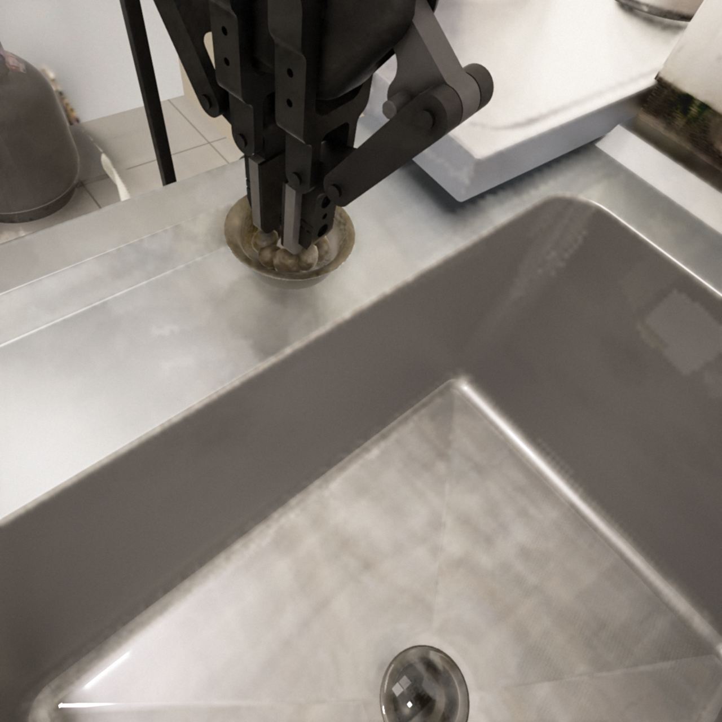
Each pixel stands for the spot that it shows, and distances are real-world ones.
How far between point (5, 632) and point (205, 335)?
186mm

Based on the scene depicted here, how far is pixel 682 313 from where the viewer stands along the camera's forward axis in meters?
0.325

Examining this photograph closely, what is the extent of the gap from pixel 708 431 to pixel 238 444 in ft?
1.102

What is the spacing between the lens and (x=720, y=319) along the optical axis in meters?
0.308

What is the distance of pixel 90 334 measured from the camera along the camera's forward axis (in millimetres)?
218

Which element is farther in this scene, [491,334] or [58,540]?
[491,334]

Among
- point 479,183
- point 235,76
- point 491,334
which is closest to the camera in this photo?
point 235,76

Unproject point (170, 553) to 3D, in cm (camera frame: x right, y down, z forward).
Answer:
(-13.4, 13.5, 33.6)

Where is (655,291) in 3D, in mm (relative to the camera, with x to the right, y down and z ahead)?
(204, -48, 331)

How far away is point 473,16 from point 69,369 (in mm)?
390

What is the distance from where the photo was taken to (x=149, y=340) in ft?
0.725

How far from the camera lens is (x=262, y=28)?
0.142m

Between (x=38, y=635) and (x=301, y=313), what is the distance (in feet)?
0.810

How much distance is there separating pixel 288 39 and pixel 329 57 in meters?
0.012

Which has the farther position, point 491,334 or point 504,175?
point 491,334

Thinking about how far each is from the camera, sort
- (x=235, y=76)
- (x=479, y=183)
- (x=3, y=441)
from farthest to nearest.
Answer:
(x=479, y=183)
(x=3, y=441)
(x=235, y=76)

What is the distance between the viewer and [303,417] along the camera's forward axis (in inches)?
12.39

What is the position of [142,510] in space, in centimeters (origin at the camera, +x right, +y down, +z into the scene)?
(-11.4, 7.8, 24.9)

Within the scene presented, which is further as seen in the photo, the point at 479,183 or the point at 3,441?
the point at 479,183

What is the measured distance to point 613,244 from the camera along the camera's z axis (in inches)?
13.27

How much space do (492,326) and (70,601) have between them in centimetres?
38.7

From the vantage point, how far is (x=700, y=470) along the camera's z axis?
1.227 ft

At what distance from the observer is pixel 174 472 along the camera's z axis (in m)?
0.242
